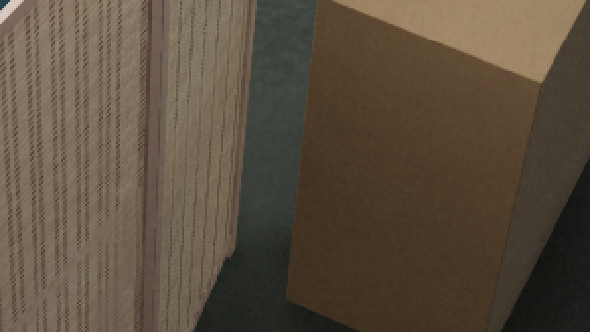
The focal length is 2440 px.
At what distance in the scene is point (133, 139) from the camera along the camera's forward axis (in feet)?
13.09

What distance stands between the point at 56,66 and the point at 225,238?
1.51 meters

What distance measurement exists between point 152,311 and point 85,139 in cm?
72.7

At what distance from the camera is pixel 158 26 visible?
3835mm

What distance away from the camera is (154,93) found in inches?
155.79

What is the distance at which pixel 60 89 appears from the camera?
3.63 m

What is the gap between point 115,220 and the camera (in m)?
4.10

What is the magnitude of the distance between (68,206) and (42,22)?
496mm

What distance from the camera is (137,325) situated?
14.589 ft

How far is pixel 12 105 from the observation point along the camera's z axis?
138.21 inches

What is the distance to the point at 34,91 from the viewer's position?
355.4 centimetres

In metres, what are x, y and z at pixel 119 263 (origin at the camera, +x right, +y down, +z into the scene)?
(-0.302, 0.168, 4.213)

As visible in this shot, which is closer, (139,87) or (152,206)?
(139,87)

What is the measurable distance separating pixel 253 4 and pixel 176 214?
40.9 centimetres

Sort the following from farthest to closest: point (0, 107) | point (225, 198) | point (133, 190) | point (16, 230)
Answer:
point (225, 198)
point (133, 190)
point (16, 230)
point (0, 107)

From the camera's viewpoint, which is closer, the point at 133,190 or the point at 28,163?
the point at 28,163

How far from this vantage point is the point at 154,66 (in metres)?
3.90

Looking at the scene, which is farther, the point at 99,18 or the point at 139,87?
the point at 139,87

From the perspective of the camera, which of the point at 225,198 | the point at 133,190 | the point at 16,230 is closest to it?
the point at 16,230

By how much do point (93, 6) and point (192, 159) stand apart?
0.86 metres

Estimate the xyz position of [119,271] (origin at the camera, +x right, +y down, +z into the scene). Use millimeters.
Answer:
(-304, 183, 4232)

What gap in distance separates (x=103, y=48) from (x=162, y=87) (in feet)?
0.96

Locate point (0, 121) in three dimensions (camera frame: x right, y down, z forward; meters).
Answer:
(-0.421, -0.064, 3.501)
